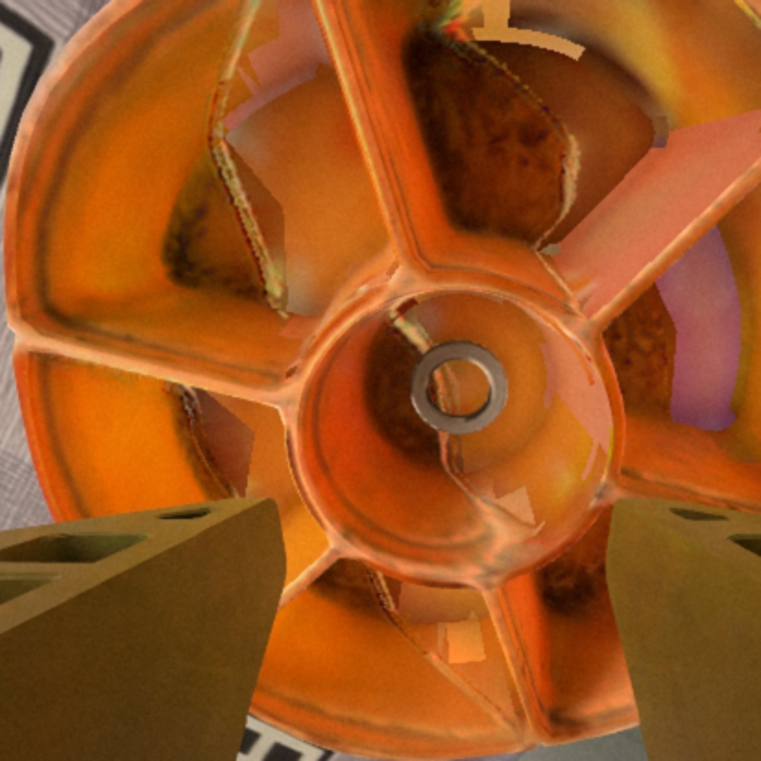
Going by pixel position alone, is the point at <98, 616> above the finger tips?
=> No.
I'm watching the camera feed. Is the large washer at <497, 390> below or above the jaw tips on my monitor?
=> Above.
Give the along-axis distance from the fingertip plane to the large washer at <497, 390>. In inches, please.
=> About 3.6 inches.
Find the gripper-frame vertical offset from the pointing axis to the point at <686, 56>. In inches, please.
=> Up: 2.7 inches.
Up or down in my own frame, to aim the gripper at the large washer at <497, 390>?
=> Down.
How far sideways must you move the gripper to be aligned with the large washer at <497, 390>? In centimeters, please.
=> Right: 1.4 centimeters.
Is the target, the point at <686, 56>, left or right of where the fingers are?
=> Right.
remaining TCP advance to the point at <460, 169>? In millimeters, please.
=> About 101 millimeters.
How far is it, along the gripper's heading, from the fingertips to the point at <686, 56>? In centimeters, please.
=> About 7.6 centimeters.
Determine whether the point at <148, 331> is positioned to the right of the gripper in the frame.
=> No.
